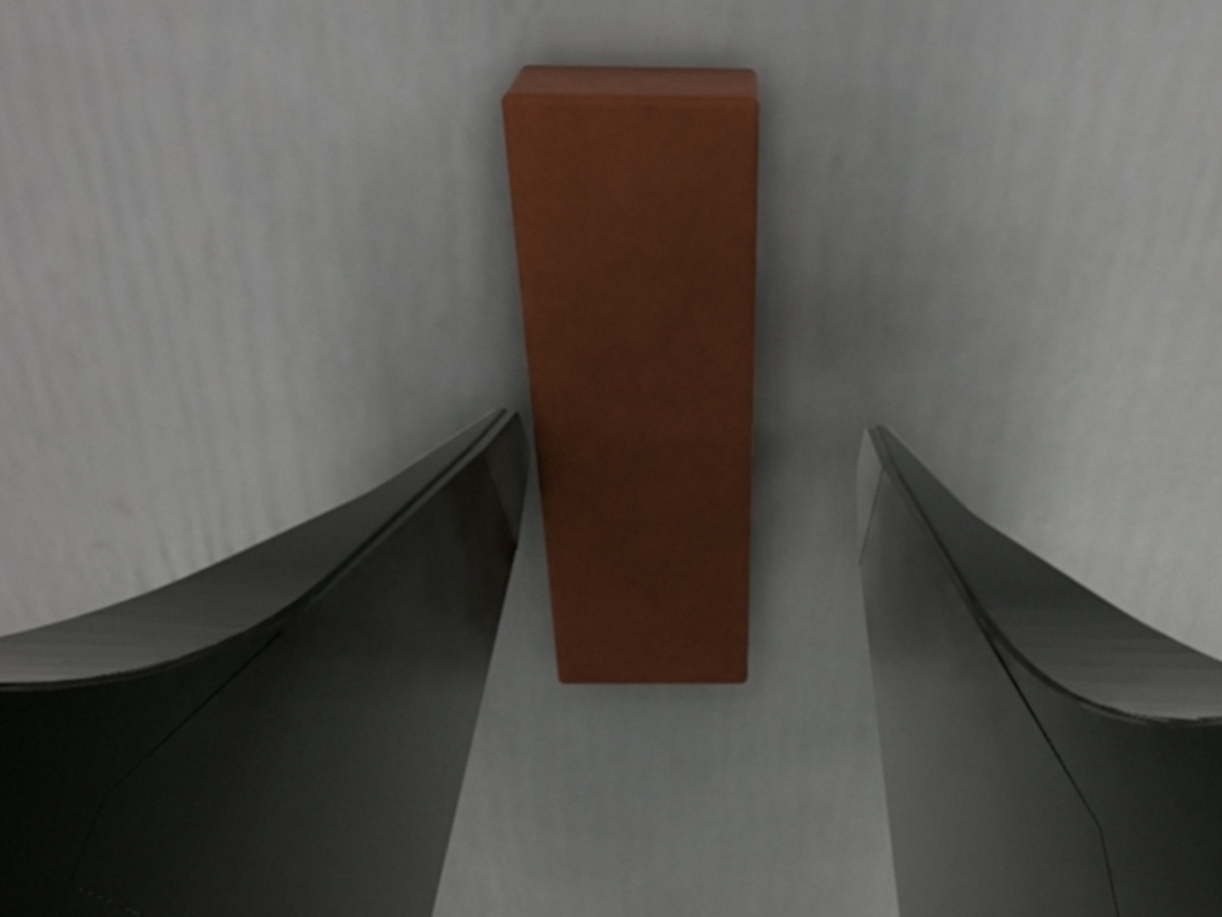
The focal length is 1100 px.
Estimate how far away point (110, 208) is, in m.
0.14
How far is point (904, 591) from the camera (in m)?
0.11
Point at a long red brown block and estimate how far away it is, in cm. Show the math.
Pixel: (647, 438)
Edge pixels: (528, 374), (754, 374)
Apparent size = 754 - 528 = 226 px
Physical size ≈ 2.9 cm
Depth = focal length × physical size / apparent size = 1100 × 2.9 / 226 = 14.1 cm
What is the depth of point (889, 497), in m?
0.12
